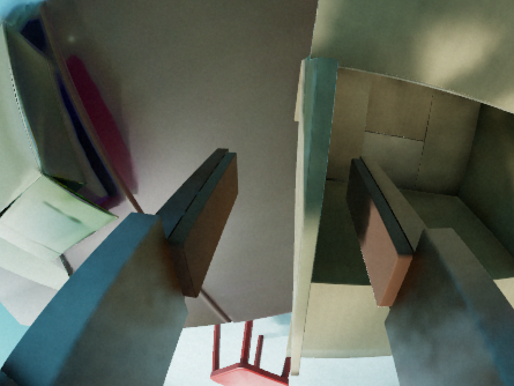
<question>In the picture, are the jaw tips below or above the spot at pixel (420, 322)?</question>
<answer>above</answer>
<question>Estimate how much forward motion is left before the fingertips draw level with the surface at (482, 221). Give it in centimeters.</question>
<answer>5.9</answer>
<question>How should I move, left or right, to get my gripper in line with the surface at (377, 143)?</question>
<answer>right</answer>
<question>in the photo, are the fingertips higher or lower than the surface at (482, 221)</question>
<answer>higher</answer>
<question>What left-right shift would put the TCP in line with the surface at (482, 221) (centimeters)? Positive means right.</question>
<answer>+14.2</answer>
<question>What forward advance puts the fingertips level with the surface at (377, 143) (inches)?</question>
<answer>4.1</answer>
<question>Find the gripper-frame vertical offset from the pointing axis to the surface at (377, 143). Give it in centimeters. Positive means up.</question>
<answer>-2.1</answer>
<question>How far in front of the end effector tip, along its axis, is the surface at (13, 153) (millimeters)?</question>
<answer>47</answer>
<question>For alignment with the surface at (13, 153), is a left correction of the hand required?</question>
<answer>yes</answer>
